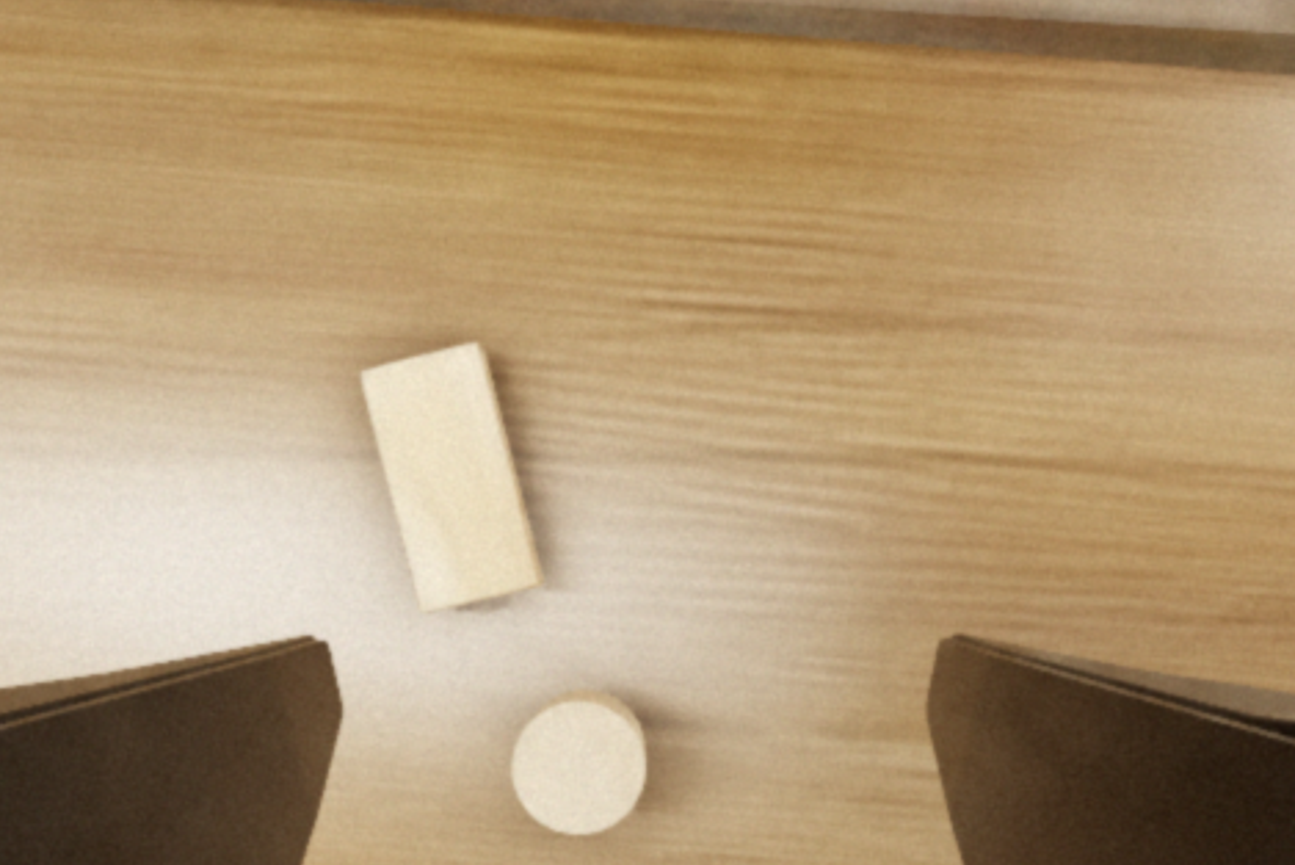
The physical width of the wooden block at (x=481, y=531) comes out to 3.0 cm.
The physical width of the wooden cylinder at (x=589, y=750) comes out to 2.9 cm.
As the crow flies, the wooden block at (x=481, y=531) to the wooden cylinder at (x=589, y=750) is 5.8 cm.
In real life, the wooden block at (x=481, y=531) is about 6.0 cm long.
